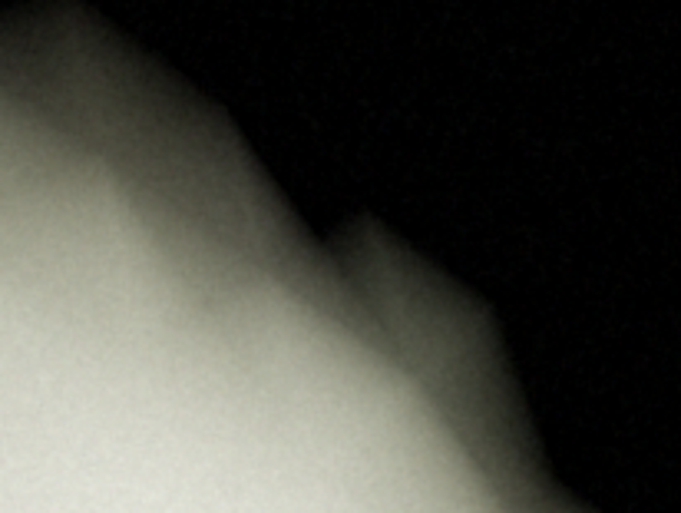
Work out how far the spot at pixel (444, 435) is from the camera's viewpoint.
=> About 153 mm from the camera.
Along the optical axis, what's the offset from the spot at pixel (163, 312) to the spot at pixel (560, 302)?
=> The gap is 47 mm.
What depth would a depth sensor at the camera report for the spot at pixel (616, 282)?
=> Roughly 195 mm from the viewpoint.
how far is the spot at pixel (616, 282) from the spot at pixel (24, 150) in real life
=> Somewhere around 85 mm.
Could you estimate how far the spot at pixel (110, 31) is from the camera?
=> It's roughly 155 mm from the lens.
